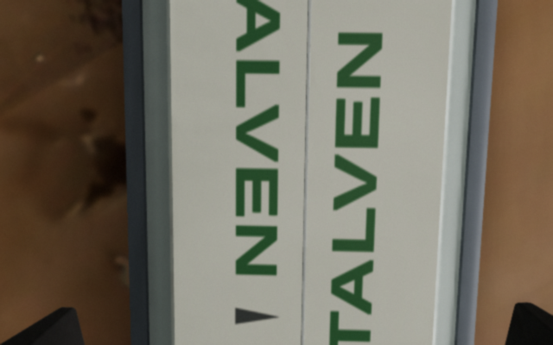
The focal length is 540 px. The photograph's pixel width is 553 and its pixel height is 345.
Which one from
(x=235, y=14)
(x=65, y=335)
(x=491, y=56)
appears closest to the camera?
(x=65, y=335)

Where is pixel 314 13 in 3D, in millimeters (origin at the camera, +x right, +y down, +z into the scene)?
(10, -43, 147)

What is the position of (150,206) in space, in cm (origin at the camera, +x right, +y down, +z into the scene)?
(-4.3, 1.2, 18.4)

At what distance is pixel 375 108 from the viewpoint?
0.491ft

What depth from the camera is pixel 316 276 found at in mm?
157

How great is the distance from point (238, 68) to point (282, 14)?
19 millimetres

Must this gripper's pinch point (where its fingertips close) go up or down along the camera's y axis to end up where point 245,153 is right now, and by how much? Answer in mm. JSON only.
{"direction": "up", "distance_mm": 38}

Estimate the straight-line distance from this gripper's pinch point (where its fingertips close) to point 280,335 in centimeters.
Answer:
5.0

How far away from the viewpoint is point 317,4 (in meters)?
0.146

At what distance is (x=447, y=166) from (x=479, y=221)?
0.070 feet

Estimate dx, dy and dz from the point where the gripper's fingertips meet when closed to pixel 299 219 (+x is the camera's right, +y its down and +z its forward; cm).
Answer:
(0.4, -1.9, 4.3)

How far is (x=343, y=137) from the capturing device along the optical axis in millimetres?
151

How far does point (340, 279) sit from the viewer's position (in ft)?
0.515

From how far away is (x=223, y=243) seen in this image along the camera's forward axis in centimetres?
15.6

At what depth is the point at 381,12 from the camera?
0.479 ft

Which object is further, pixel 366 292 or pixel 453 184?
pixel 453 184

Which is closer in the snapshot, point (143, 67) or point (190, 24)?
point (190, 24)

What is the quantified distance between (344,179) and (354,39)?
0.039 metres

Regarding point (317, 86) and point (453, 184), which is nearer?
point (317, 86)

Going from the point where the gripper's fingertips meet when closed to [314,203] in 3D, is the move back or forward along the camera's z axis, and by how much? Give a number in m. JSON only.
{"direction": "forward", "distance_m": 0.042}

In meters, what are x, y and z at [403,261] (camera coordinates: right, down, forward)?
(0.037, 0.026, 0.156)

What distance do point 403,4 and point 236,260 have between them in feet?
0.282

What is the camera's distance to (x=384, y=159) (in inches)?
5.96

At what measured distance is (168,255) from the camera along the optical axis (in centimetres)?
18.6

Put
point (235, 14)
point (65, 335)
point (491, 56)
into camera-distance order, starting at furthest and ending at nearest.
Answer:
point (491, 56)
point (235, 14)
point (65, 335)

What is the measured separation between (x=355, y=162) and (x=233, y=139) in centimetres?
3.5
